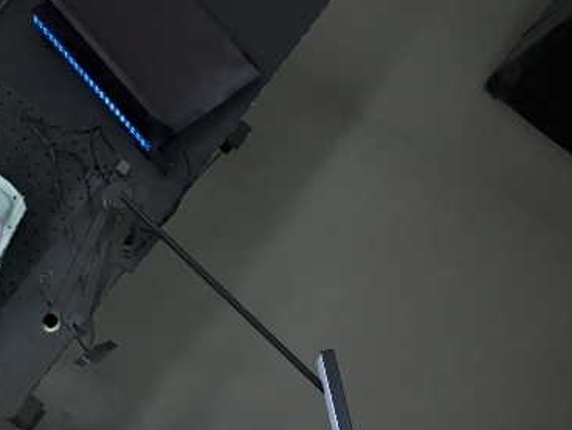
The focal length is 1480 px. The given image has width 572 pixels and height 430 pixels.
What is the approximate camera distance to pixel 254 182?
3.64m

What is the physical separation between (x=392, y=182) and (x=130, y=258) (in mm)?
1132

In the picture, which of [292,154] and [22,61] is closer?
[22,61]

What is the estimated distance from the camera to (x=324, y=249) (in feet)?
11.90

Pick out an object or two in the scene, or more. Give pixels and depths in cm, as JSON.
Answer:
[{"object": "laptop", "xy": [169, 42], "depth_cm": 275.7}]

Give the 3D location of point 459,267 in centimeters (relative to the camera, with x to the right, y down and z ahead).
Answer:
(42.6, 13.0, 366.9)

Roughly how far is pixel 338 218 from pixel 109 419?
0.75 m

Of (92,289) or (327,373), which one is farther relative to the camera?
(92,289)

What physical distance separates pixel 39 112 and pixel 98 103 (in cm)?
11.4

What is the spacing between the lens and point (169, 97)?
2.71 meters

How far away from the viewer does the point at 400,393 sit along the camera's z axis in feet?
11.71

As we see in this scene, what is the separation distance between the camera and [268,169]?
3.65m

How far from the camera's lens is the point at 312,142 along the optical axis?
3.69 metres

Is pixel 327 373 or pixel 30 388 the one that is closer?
pixel 327 373

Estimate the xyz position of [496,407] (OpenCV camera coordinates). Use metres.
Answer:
(0.507, 0.464, 3.599)

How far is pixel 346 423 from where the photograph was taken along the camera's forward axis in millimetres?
2161

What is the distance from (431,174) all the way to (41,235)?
1.30 m

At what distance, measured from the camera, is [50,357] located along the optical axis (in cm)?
266.5
